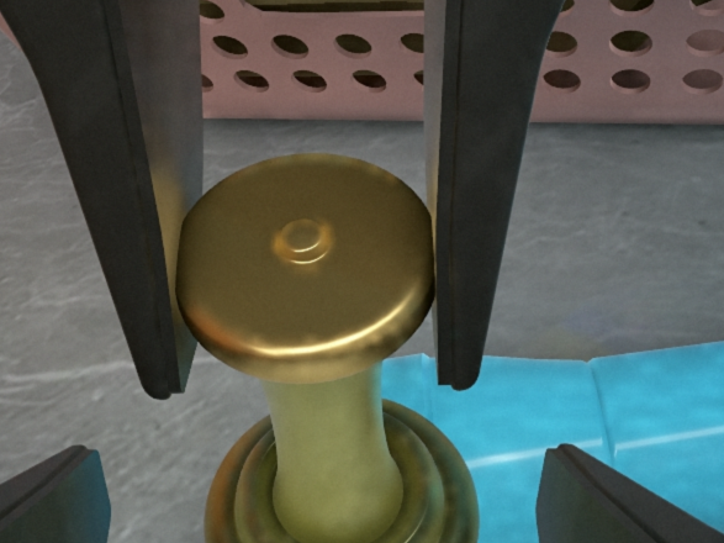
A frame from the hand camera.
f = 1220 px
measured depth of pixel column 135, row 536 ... 28 centimeters
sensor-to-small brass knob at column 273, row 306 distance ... 9 centimeters
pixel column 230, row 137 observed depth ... 35 centimeters
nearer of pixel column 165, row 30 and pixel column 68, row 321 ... pixel column 165, row 30
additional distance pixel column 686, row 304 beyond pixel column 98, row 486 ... 16 centimeters
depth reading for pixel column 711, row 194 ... 30 centimeters
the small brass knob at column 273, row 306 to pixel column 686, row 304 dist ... 20 centimeters
